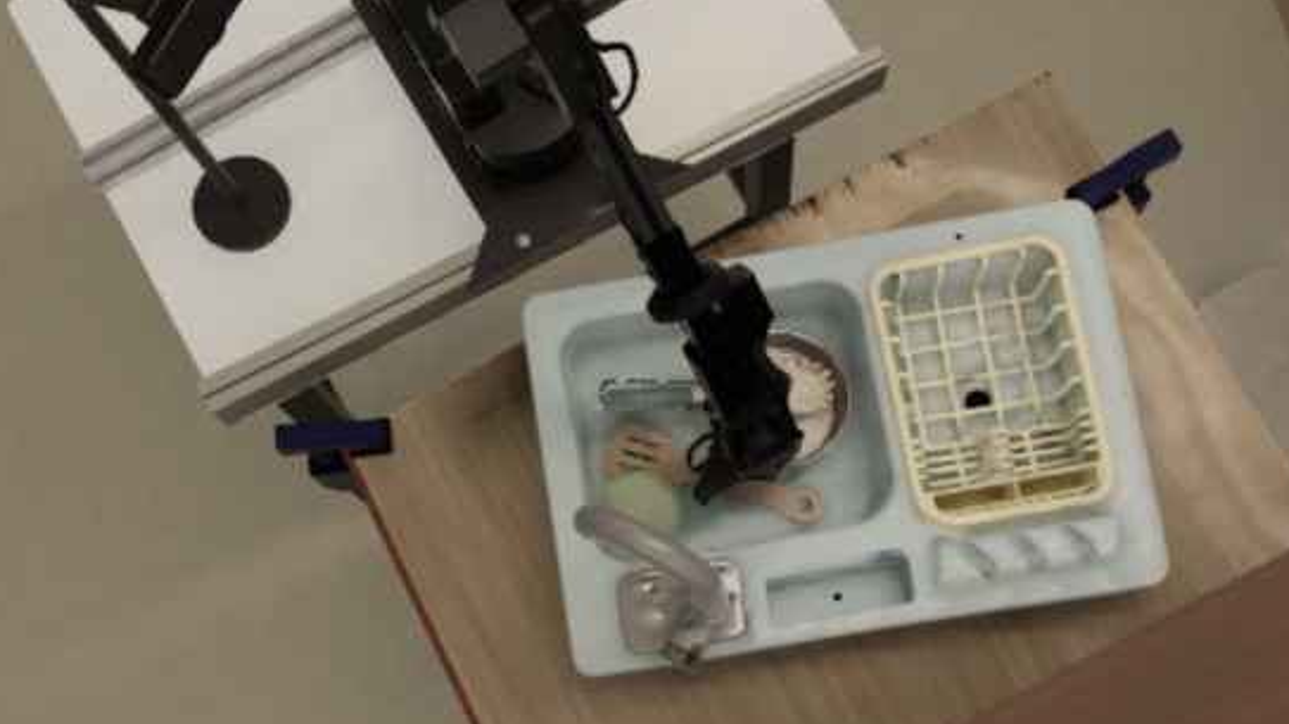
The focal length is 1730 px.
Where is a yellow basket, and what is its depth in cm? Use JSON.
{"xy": [1055, 480], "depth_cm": 117.2}
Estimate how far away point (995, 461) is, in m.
1.20
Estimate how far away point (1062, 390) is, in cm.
116.8
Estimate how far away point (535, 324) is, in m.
1.19
